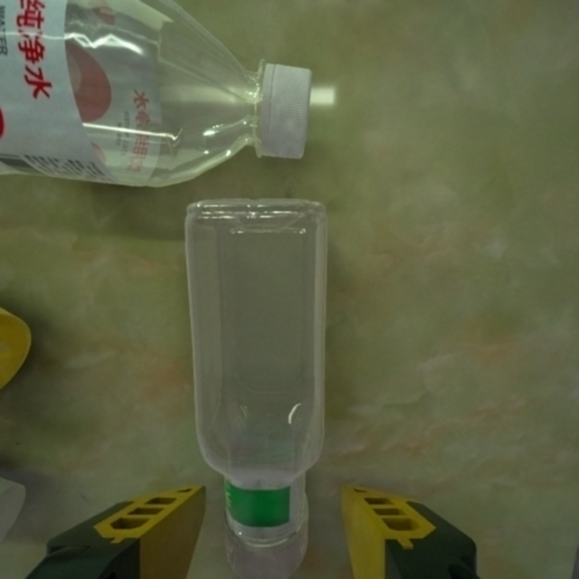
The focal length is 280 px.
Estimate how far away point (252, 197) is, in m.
0.147
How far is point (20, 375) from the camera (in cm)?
16.2
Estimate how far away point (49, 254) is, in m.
0.152
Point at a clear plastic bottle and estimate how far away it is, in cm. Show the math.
Position in the image: (273, 243)
Endpoints: (193, 376), (323, 376)
Apparent size = 323 - 193 = 130 px
Actual size ≈ 4.9 cm
Depth = focal length * actual size / apparent size = 280 * 4.9 / 130 = 10.6 cm
